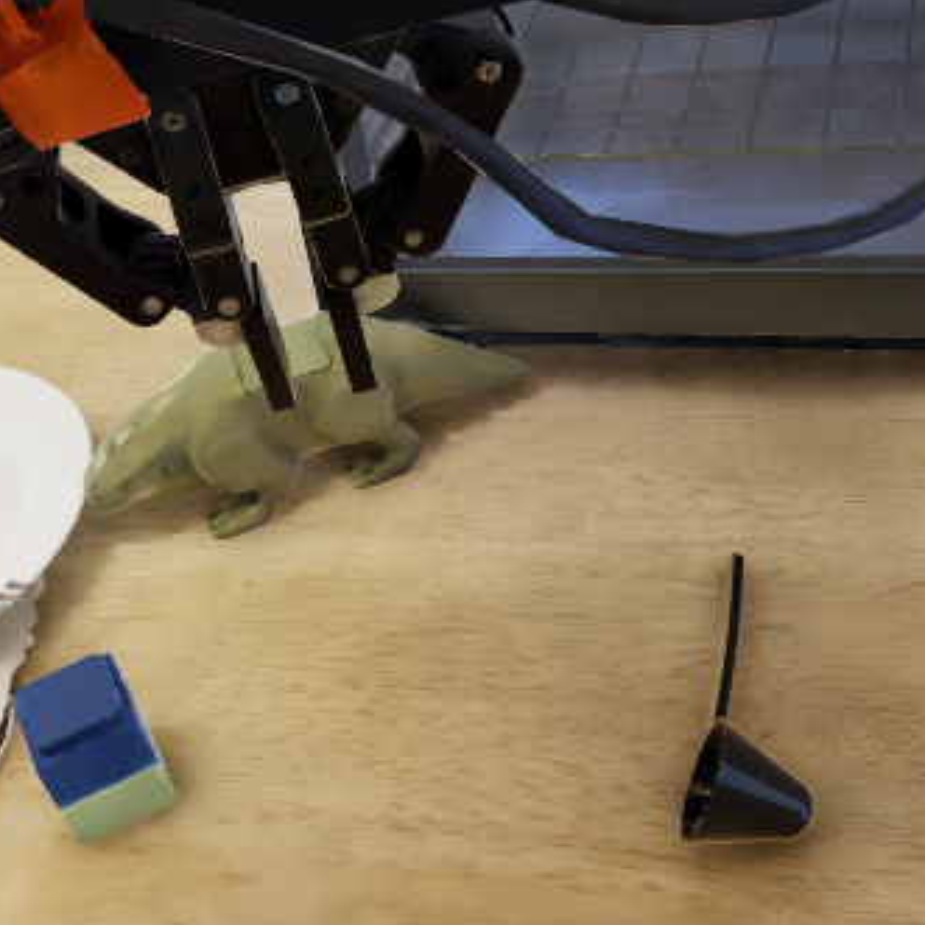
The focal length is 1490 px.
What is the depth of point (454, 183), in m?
0.350
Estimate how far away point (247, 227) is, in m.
0.680
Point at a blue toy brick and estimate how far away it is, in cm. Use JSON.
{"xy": [76, 714], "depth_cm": 42.6}
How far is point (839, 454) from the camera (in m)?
0.497
